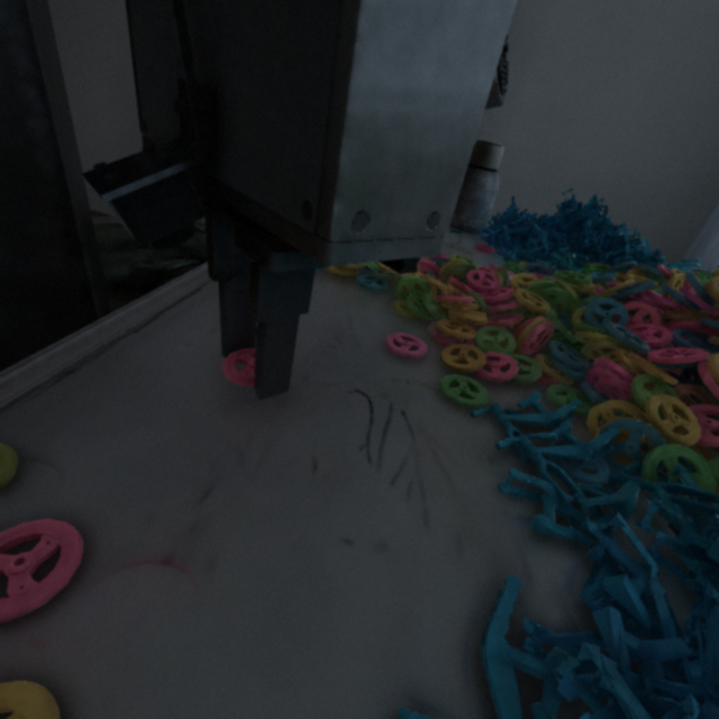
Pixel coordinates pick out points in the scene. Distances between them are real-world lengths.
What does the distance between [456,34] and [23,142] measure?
1.521 ft

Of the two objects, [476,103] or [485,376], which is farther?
[485,376]

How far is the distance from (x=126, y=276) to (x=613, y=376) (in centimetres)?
129.6

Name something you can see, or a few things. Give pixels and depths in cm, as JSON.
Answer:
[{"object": "pink wheel", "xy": [248, 357], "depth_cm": 19.6}, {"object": "yellow wheel", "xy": [690, 426], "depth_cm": 21.0}]

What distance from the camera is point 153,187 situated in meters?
0.11

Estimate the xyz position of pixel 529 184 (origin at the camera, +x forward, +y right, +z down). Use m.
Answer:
(1.787, 0.798, -0.819)

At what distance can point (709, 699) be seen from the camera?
10.3 centimetres

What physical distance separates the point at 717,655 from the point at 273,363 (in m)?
0.17

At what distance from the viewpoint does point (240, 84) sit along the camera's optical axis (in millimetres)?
100

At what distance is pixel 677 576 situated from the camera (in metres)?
0.15

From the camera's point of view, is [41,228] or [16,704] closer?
[16,704]

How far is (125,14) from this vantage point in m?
1.38

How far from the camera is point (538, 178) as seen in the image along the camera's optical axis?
1.77 meters

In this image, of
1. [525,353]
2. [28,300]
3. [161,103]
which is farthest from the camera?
[28,300]

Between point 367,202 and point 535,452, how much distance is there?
0.16 meters

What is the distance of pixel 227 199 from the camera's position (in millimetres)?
122

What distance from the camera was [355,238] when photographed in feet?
0.30

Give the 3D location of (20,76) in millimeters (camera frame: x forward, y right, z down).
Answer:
(339, -302, -252)
